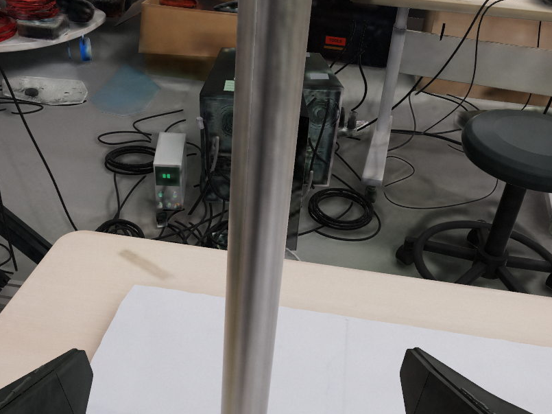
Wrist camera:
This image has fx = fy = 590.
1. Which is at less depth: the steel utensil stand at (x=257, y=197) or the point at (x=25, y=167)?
steel utensil stand at (x=257, y=197)
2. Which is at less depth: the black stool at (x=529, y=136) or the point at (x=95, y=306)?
point at (x=95, y=306)
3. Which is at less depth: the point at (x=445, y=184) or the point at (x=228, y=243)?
point at (x=228, y=243)
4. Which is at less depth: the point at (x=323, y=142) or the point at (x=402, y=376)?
point at (x=402, y=376)
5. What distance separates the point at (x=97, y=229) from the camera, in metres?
1.60
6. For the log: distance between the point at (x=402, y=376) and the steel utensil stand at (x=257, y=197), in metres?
0.06
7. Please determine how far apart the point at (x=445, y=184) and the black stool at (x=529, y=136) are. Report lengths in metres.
0.71
